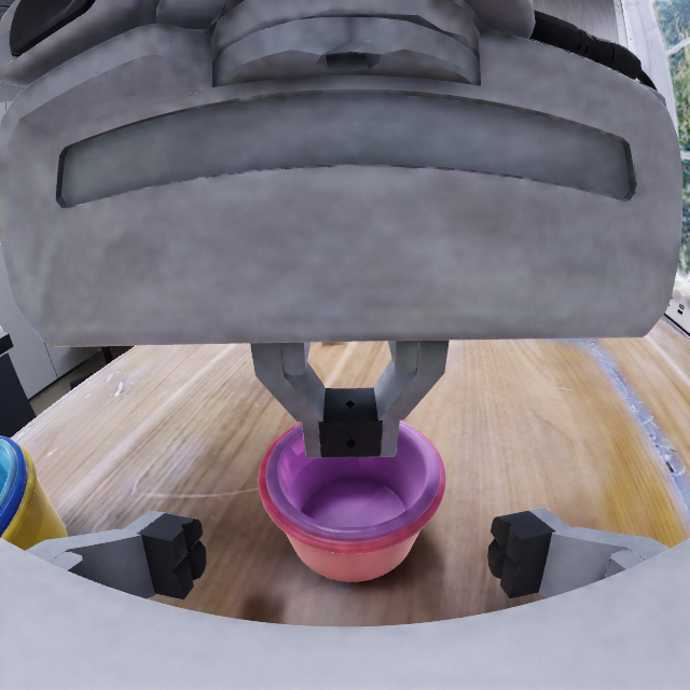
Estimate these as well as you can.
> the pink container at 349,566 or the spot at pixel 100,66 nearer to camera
The spot at pixel 100,66
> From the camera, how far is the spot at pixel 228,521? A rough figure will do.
14 cm
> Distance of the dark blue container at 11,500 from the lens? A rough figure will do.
8 cm
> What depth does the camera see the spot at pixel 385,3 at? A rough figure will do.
4 cm
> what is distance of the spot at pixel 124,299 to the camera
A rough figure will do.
7 cm
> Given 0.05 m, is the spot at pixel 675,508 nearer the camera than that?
Nope
